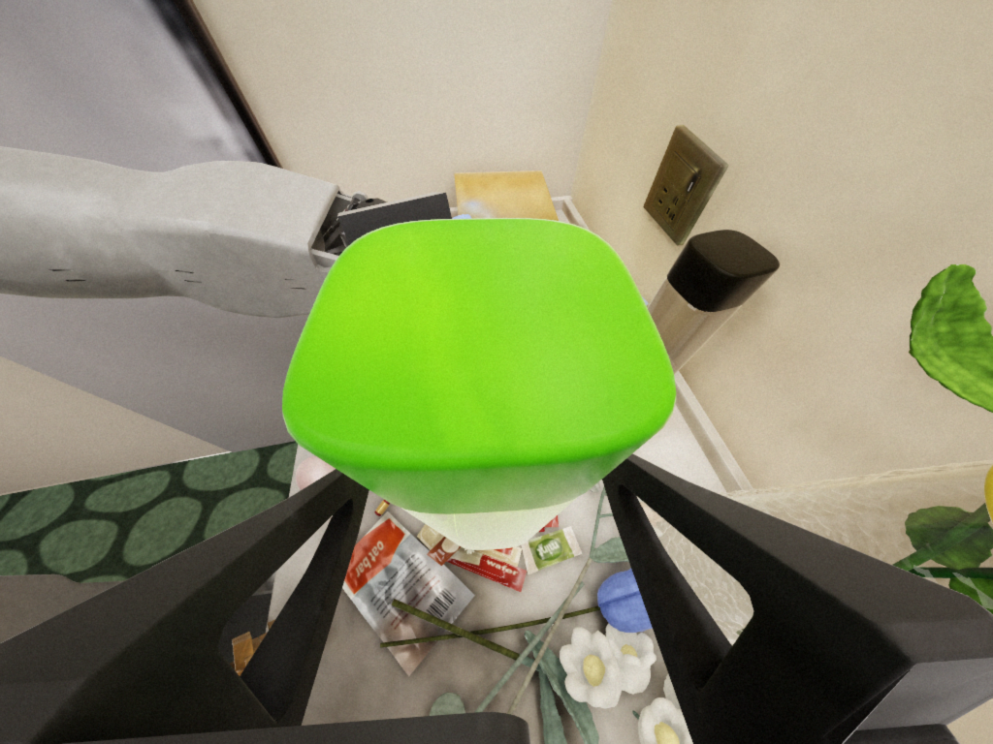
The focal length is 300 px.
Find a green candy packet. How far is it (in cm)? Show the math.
Pixel: (541, 554)
Endpoints: (524, 559), (575, 539)
Size in pixels = sqrt((575 - 524)^2 + (559 - 539)^2) = 55 px
Real size: about 5.4 cm
Depth = focal length * real size / size in pixels = 300 * 5.4 / 55 = 29.5 cm
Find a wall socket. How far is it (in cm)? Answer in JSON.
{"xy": [685, 162], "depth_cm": 32.3}
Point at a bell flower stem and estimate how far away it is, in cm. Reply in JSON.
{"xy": [614, 547], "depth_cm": 26.8}
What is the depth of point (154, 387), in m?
0.820
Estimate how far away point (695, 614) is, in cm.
7.9
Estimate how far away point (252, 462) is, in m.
1.203
